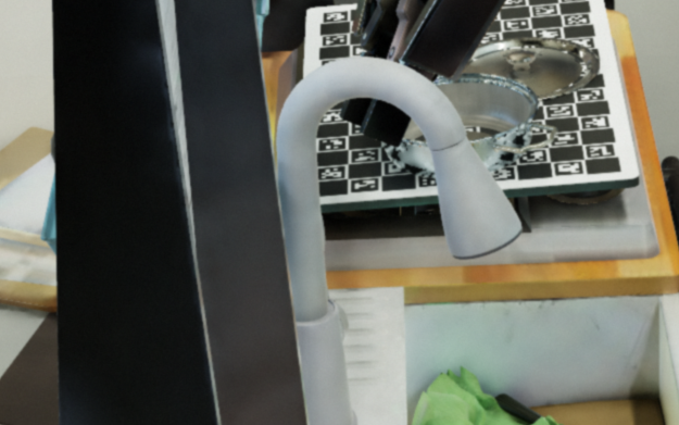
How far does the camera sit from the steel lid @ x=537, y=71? 1.72m.
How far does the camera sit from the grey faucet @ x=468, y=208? 1.32m.
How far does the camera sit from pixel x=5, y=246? 2.86m.
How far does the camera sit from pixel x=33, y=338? 2.69m.
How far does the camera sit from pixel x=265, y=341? 1.20m.
